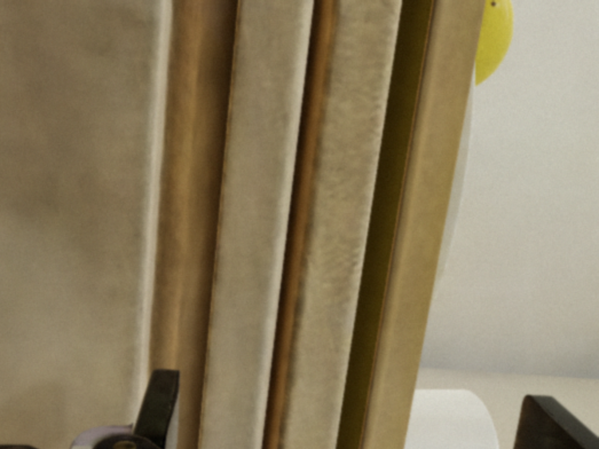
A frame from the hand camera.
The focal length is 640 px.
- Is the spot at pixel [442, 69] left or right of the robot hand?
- Easy: right.
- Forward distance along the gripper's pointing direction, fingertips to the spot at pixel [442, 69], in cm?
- Close to 6.1 cm.
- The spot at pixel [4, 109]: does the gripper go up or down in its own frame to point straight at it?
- Move the gripper up.
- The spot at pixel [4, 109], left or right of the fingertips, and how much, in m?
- I'd say 0.097 m to the left.
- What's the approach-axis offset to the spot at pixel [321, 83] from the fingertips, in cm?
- 4.2 cm more.
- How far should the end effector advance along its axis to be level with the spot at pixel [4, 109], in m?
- The spot at pixel [4, 109] is 0.031 m ahead.
